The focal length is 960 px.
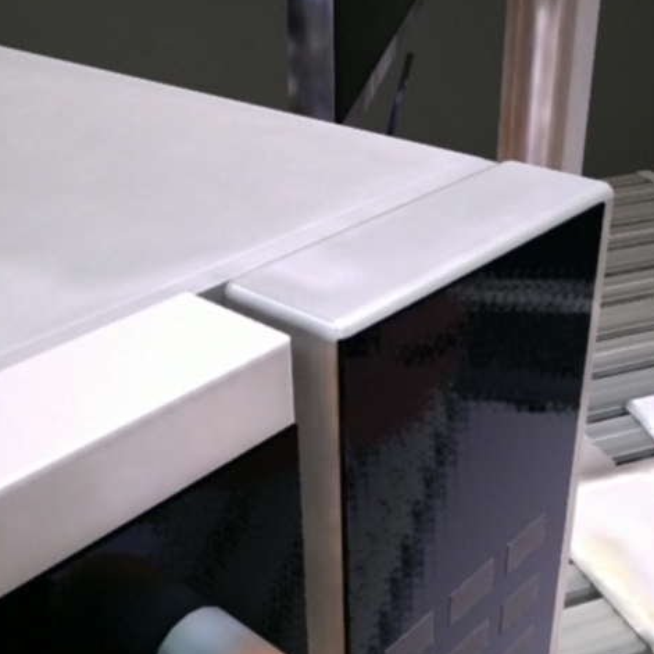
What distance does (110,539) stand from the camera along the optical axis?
0.367 ft

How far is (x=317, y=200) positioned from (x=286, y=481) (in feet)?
0.195

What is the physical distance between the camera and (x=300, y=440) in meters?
0.144

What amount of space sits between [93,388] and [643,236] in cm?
80.9

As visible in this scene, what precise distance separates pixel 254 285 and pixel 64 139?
90mm

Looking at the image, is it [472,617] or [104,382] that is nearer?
[104,382]

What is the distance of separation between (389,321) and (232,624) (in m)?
0.047

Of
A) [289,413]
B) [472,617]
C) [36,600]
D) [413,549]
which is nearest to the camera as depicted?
[36,600]

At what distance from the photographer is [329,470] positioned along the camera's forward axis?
14.2 cm

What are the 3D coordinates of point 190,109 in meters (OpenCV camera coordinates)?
(-0.032, -0.052, 0.232)

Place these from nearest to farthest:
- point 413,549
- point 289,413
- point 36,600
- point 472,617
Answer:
point 36,600 < point 289,413 < point 413,549 < point 472,617

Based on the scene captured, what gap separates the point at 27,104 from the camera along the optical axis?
23.9cm

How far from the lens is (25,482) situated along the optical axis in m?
0.101

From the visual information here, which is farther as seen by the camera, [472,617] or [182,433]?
[472,617]

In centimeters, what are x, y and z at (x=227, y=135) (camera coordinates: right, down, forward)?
(-2.2, -4.1, 21.2)

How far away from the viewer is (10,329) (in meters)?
0.131

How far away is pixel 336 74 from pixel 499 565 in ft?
1.092

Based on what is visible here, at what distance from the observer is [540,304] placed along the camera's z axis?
6.65 inches

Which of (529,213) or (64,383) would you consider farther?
(529,213)

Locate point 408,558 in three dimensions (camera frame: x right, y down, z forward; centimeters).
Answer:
(1.4, 3.9, 16.2)

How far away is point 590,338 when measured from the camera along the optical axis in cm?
19.1

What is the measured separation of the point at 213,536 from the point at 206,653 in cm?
1.5

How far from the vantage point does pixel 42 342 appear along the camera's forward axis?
0.128 m
